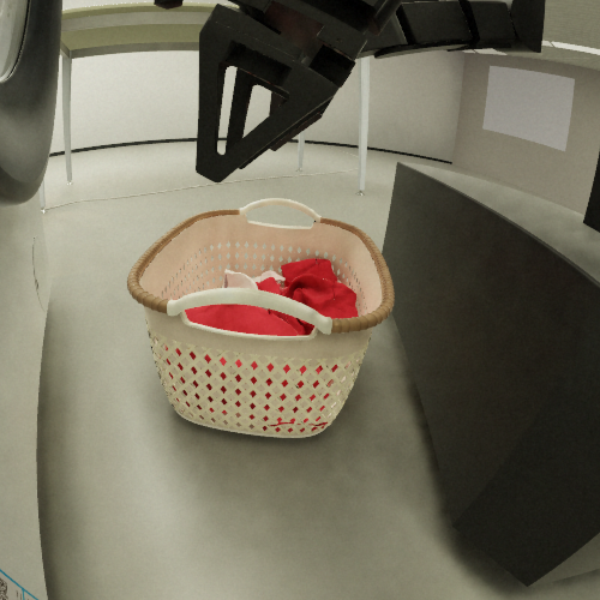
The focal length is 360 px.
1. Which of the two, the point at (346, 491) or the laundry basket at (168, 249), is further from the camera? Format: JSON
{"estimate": "laundry basket at (168, 249)"}
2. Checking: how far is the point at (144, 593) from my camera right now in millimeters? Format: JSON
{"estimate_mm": 180}
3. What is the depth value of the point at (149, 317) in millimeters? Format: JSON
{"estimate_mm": 276}
